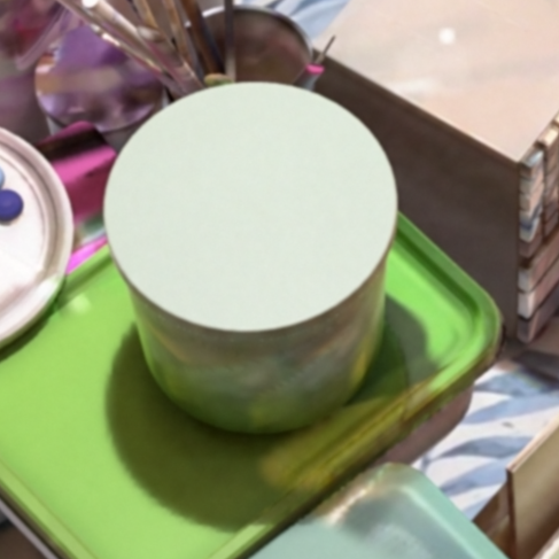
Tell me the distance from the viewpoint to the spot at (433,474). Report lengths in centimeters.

176

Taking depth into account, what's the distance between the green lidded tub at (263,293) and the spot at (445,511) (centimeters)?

12

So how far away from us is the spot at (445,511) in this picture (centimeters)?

155

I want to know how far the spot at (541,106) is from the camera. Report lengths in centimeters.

168

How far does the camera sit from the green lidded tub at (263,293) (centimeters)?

149

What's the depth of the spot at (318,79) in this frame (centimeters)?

172

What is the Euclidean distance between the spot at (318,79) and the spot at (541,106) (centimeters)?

10

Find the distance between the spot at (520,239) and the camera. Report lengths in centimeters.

172

